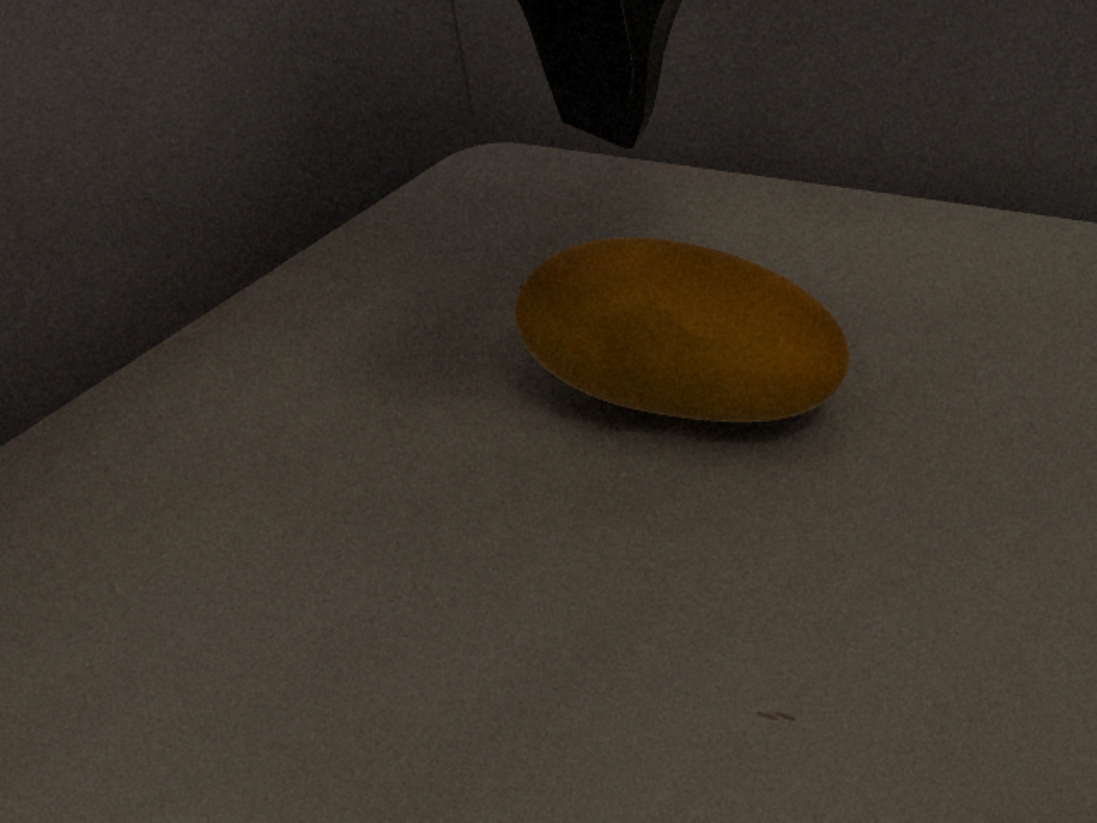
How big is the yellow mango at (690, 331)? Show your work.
Physical size ≈ 11.2 cm
Edges: (516, 297), (848, 363)
Size in the image = √((848 - 516)² + (363 - 297)²) = 338 px
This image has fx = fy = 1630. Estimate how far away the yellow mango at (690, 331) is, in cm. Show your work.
Depth = focal length · physical size / size in the image = 1630 · 11.2 / 338 = 54.0 cm
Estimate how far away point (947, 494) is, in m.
0.48
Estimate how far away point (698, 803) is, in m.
0.39
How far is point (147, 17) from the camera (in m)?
0.60
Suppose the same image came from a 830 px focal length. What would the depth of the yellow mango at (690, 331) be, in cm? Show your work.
Depth = focal length · physical size / size in the image = 830 · 11.2 / 338 = 27.5 cm
